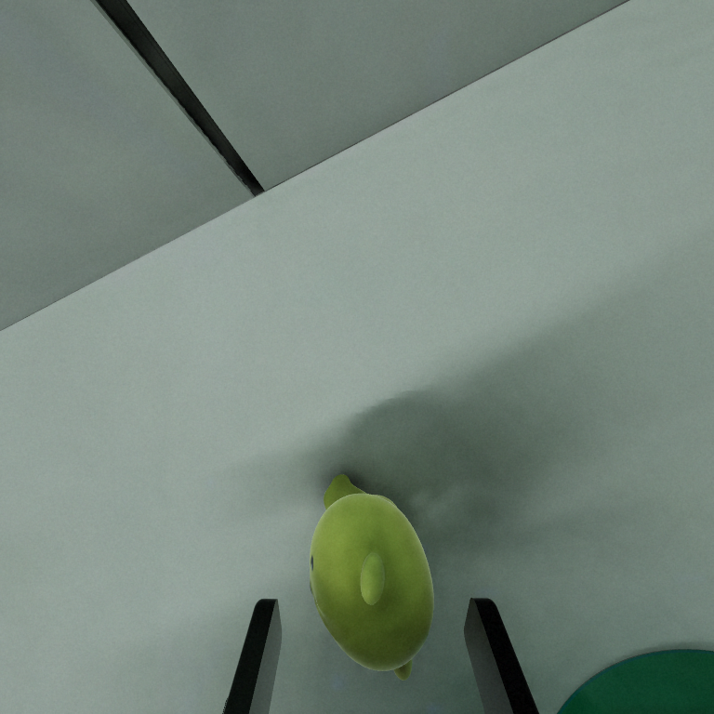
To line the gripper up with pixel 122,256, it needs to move 14.1 centimeters left.
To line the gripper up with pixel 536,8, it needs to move 7.6 centimeters right.
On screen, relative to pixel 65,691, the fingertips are higher.
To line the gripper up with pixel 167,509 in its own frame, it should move 11.3 centimeters left and 2.9 centimeters down.
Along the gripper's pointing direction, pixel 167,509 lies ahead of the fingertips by 6.3 centimeters.
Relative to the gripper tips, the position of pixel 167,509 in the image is higher.
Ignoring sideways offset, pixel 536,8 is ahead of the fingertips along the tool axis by 11.5 centimeters.
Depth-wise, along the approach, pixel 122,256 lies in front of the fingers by 11.4 centimeters.
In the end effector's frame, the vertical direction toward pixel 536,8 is up.
